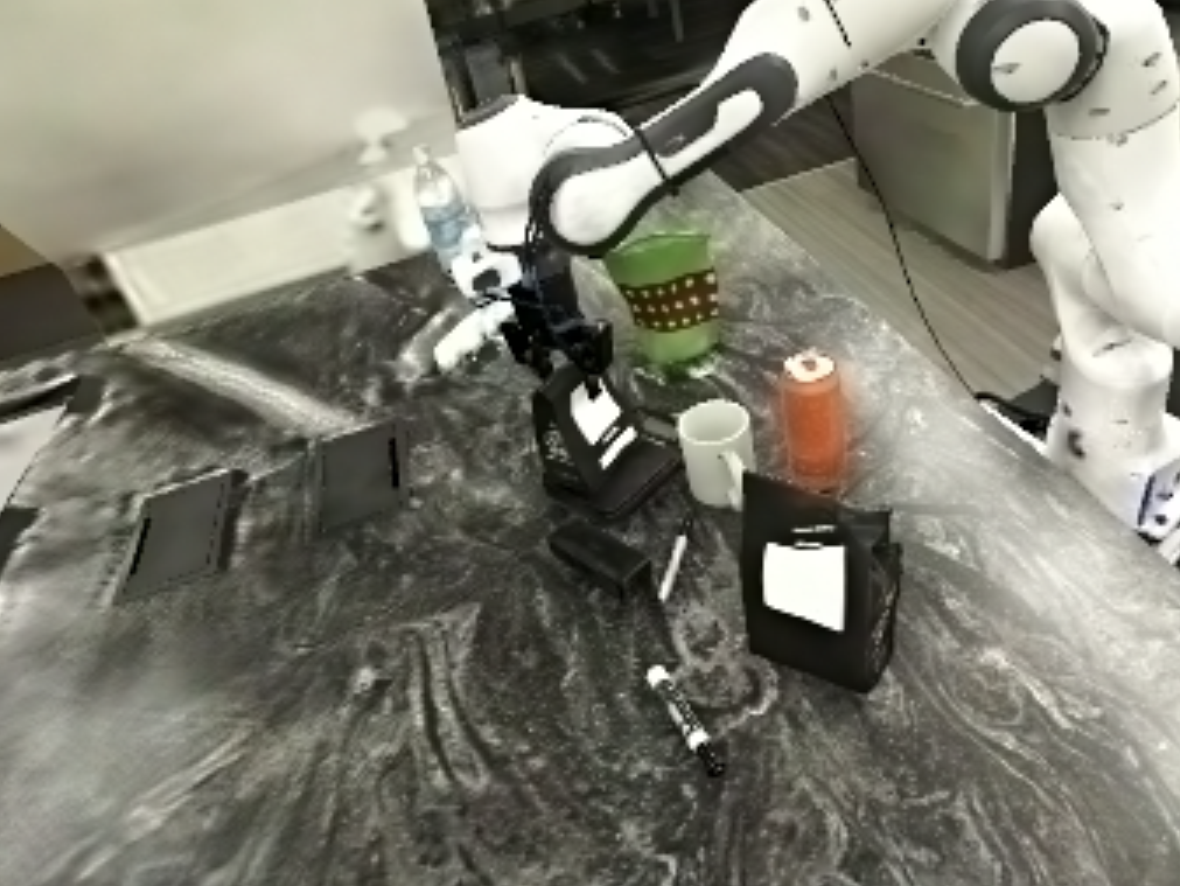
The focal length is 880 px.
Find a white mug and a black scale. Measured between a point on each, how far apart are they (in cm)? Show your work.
White mug: pixel (719, 425), depth ≈ 105.4 cm
Black scale: pixel (663, 450), depth ≈ 109.2 cm
Gap across the image ≈ 7.2 cm
Depth gap = 109.2 - 105.4 = 3.8 cm
Distance = √(gap across the image² + depth gap²) = √(7.2² + 3.8²) = 8.1 cm
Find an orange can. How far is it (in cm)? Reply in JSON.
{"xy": [800, 386], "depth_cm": 93.8}
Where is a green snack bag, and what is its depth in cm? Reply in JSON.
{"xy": [681, 292], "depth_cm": 125.1}
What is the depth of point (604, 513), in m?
1.026
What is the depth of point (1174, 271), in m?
0.849
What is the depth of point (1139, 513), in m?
1.058
